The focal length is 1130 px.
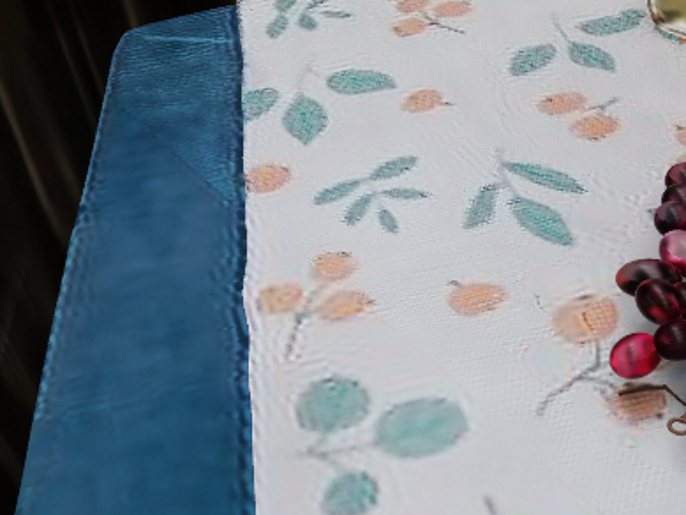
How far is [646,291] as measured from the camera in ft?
1.381

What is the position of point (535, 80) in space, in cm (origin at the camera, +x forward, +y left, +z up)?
(60.4, -10.3, 9.5)

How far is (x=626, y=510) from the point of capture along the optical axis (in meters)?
0.391

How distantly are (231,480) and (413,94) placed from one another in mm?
259

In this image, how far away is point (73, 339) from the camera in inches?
20.64

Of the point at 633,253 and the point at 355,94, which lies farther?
the point at 355,94

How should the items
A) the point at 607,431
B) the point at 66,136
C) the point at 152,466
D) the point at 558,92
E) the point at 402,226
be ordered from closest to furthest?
the point at 607,431 → the point at 152,466 → the point at 402,226 → the point at 558,92 → the point at 66,136

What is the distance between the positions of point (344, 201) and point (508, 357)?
5.43 inches

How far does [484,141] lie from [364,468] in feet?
0.676

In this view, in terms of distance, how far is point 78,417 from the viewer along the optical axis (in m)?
0.486

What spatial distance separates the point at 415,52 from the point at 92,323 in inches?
9.61

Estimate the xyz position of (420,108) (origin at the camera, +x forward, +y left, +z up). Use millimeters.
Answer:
(603, -41, 80)

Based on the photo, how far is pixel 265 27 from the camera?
697 millimetres

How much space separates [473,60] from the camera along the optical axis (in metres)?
0.628

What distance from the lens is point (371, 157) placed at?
577 millimetres

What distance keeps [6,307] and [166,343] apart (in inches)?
22.13

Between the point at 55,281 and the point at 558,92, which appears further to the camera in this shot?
the point at 55,281

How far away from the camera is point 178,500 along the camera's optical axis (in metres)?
0.441

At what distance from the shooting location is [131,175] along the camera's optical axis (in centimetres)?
61.6

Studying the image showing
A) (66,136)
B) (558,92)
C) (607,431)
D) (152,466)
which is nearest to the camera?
(607,431)

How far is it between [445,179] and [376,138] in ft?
0.183

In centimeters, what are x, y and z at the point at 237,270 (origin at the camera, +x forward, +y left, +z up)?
(53.8, 5.0, -0.6)
